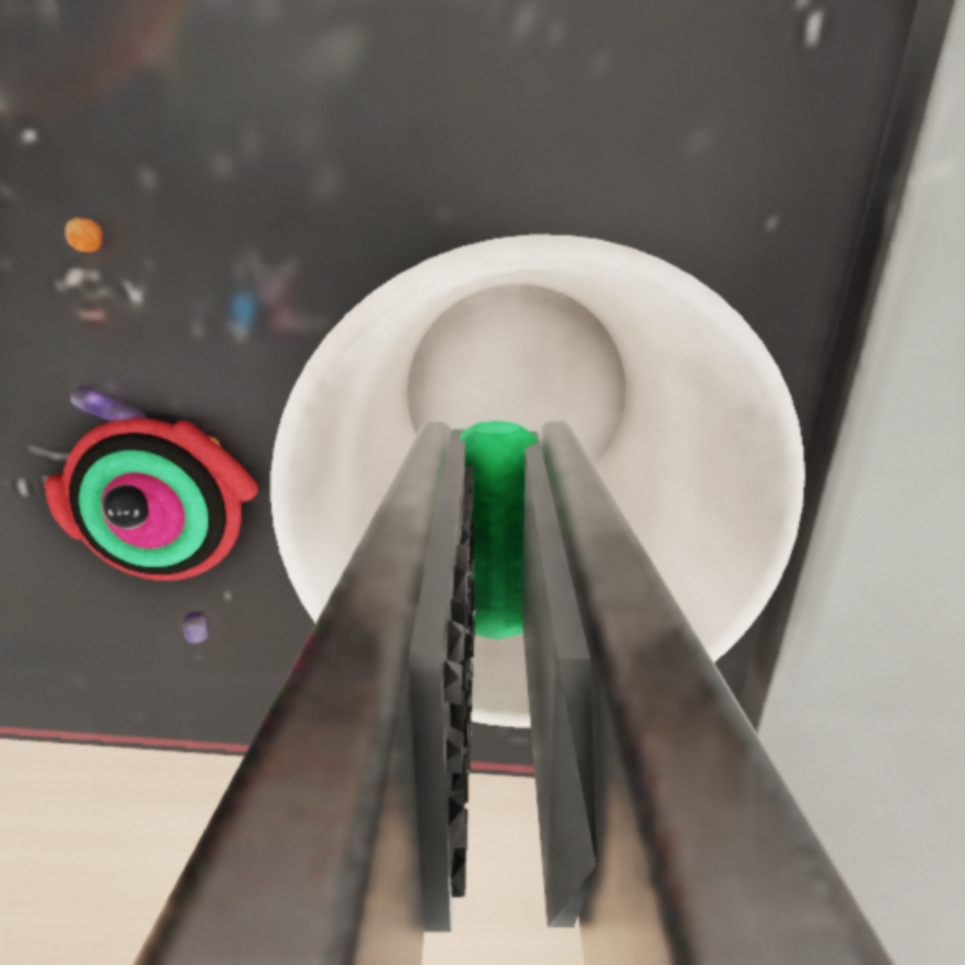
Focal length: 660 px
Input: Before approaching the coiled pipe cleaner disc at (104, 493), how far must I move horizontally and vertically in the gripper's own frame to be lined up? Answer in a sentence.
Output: Aligning the claw with the coiled pipe cleaner disc at (104, 493) in the tool frame takes 9 cm left and 2 cm down.
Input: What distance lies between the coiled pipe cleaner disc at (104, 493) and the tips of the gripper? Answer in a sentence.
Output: Measured at the fingertips, my distance to the coiled pipe cleaner disc at (104, 493) is 11 cm.
